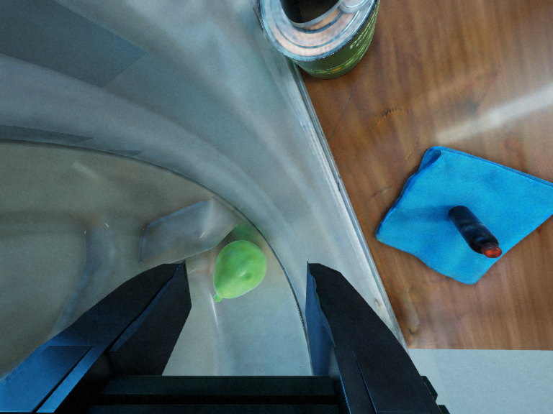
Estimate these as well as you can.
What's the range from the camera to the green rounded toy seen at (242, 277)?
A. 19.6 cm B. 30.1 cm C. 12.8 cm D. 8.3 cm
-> C. 12.8 cm
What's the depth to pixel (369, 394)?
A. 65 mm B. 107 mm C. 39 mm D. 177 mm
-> C. 39 mm
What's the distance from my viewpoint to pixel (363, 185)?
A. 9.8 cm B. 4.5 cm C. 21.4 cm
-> C. 21.4 cm
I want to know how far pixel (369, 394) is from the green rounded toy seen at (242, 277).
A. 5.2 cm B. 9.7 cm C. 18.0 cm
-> B. 9.7 cm
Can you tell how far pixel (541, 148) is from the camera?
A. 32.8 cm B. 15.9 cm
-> B. 15.9 cm
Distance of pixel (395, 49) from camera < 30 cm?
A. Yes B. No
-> A. Yes
